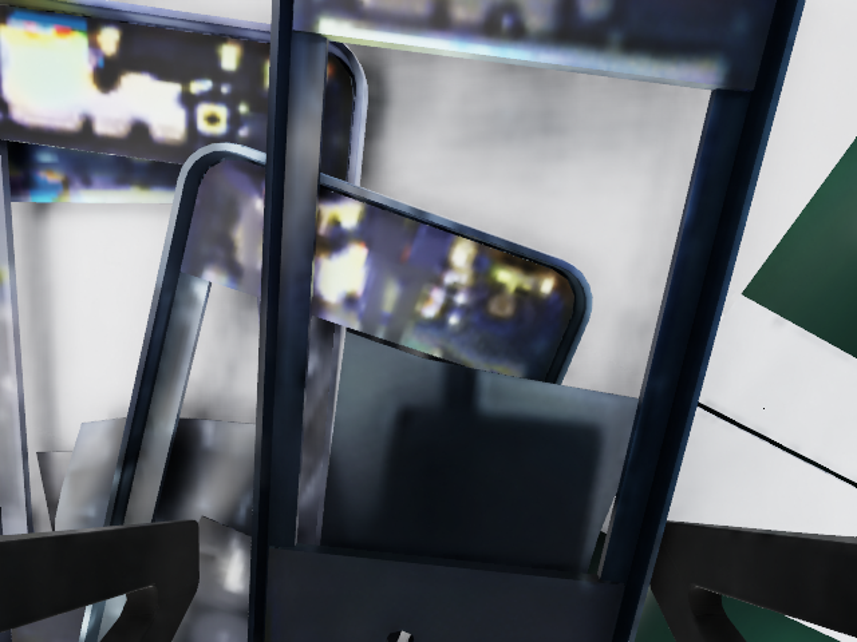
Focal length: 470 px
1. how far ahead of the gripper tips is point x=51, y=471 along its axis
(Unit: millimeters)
19
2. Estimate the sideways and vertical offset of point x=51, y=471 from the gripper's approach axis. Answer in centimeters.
left: 9.2, up: 1.1
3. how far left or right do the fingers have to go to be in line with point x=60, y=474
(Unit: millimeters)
left: 90
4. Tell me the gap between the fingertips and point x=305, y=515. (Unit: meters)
0.030
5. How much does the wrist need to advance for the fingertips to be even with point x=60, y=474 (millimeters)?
19
